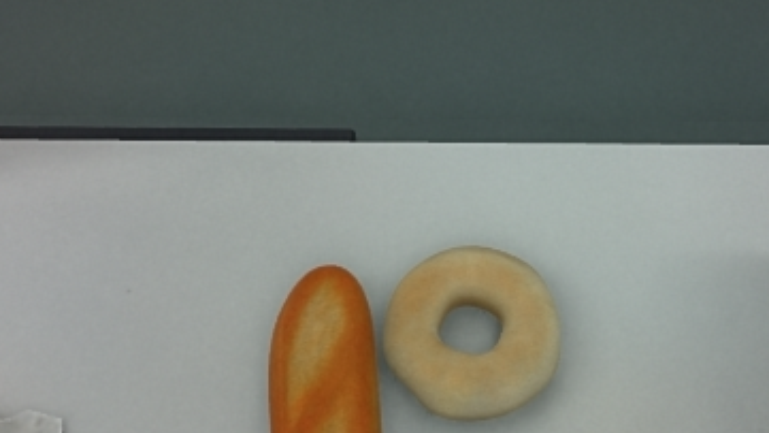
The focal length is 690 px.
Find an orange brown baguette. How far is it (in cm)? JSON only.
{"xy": [303, 382], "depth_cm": 37.2}
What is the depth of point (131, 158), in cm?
48.6
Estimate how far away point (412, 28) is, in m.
1.621
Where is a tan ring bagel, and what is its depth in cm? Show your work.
Location: (461, 387)
Opposite edges: (383, 332), (559, 332)
Span in the image = 559 − 383 = 176 px
Physical span ≈ 10.2 cm
Depth = focal length × physical span ÷ span in the image = 690 × 10.2 ÷ 176 = 40.0 cm
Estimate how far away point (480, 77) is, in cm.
155.3
